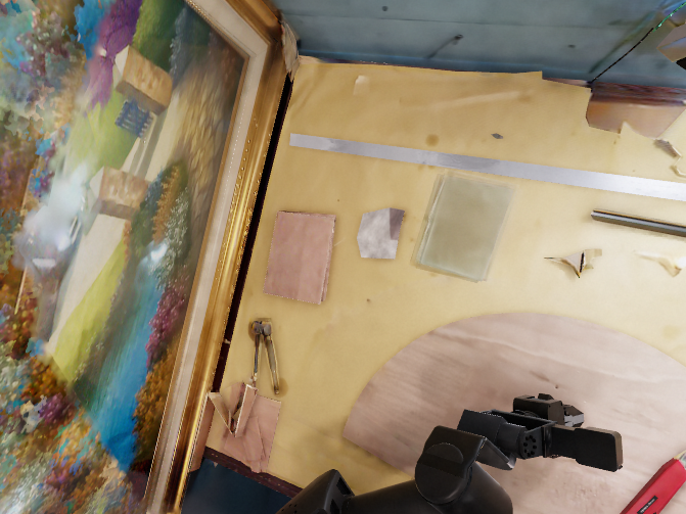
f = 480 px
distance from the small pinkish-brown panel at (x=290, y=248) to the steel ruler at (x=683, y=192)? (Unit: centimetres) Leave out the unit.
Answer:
67.1
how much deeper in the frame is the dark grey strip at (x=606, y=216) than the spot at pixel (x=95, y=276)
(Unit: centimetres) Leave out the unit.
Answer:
18.8
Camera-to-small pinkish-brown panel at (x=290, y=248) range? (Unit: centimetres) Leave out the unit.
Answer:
100.0
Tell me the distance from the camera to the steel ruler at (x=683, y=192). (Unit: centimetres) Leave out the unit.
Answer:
85.8
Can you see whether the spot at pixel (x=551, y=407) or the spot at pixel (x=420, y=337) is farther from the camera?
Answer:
spot at pixel (x=420, y=337)
